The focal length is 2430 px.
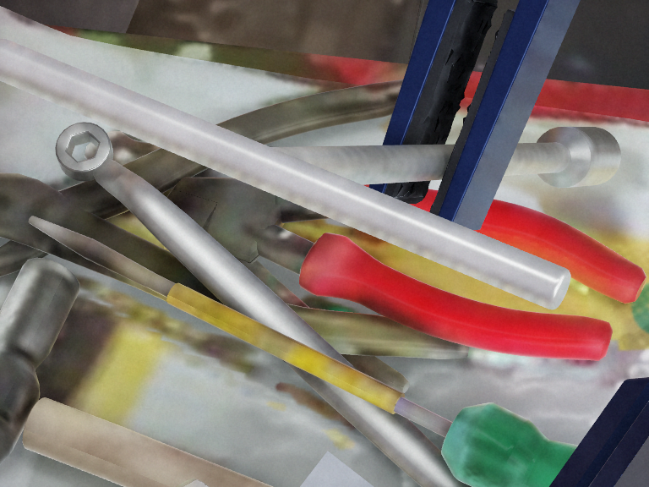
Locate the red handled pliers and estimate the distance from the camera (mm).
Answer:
[343,268], 874 mm

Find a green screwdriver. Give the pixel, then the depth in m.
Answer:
[486, 429], 0.821 m

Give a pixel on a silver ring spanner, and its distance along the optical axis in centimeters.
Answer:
(239, 281), 87.4 centimeters

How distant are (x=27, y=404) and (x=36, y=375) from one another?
0.014m

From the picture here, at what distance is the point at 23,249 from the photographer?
0.907 m

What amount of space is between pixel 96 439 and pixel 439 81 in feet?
1.082

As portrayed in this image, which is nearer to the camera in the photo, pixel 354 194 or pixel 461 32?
pixel 354 194

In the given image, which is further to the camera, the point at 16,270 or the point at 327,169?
the point at 16,270

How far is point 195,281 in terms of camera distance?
2.905 feet

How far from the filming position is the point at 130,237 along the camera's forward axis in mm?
900

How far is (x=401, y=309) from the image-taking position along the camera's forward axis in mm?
866

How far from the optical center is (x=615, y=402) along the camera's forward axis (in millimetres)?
347

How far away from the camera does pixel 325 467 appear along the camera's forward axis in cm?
30.4

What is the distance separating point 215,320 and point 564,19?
333 millimetres

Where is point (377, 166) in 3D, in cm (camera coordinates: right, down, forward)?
(1.1, -1.6, 50.2)

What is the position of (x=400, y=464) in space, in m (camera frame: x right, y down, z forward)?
(0.026, 0.077, 0.846)

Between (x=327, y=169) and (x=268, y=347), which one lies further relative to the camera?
(x=268, y=347)

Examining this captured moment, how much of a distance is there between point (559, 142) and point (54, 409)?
26.6 centimetres

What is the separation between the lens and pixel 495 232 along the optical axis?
88.9 cm

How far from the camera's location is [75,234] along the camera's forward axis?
34.95 inches
